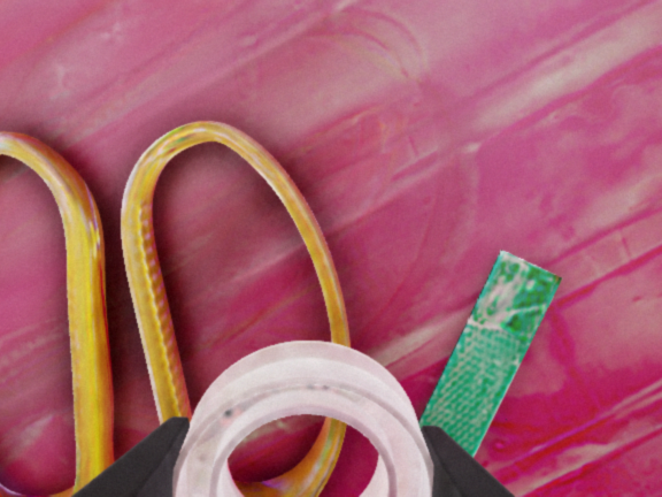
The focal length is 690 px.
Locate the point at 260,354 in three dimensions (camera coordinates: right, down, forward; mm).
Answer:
(-11, 17, 111)

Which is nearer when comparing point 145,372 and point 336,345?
point 336,345

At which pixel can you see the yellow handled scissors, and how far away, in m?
(84, 255), 0.140 m

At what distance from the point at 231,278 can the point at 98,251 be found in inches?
1.15

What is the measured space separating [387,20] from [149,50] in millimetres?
51

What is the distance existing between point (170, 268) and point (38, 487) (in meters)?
0.062

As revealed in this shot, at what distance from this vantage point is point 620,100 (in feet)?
0.490

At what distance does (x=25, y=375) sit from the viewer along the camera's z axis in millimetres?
157

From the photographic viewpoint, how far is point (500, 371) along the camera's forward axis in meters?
0.158

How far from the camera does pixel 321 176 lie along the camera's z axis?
151 millimetres

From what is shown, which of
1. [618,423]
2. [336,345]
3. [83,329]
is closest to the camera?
[336,345]

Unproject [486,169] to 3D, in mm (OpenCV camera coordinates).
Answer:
(34, -17, 151)

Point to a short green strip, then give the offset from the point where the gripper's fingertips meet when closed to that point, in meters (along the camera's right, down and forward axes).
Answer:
(468, 377), offset (0.036, -0.004, 0.043)

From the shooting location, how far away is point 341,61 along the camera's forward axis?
14.6 centimetres

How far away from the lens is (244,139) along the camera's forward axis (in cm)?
13.6

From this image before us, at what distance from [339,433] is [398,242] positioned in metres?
0.043

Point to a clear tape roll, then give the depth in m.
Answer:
(329,381), 0.097 m

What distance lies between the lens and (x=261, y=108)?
14.8cm

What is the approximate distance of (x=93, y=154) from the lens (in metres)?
0.148

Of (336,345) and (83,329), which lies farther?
(83,329)
